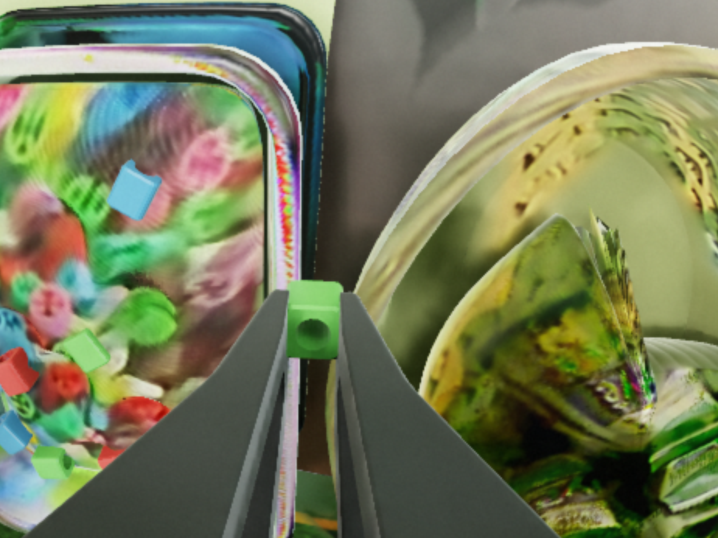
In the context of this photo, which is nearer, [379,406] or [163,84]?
[379,406]

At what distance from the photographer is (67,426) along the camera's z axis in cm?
18.5

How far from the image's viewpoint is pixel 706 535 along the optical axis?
204mm

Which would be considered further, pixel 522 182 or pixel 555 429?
pixel 522 182

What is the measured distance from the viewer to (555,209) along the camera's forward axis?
8.53 inches

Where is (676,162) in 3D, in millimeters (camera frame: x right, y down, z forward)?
(120, -38, 203)

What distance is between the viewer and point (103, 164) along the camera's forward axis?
14.7cm

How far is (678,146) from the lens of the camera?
195mm

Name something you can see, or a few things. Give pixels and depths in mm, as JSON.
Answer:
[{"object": "light blue block", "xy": [131, 202], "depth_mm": 146}, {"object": "light green block", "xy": [83, 355], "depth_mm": 167}]

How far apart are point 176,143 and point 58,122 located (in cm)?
3.5

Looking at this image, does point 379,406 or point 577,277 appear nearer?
point 379,406

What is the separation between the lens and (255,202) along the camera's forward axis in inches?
6.34

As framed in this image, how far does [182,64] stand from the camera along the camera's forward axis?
0.119 m

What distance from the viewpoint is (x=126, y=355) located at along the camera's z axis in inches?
6.73

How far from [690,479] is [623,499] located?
2.8 centimetres

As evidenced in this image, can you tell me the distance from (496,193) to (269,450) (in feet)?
0.473

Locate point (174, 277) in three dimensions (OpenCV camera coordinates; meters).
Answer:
(-0.051, 0.003, 0.161)

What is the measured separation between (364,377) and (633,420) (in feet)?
0.463
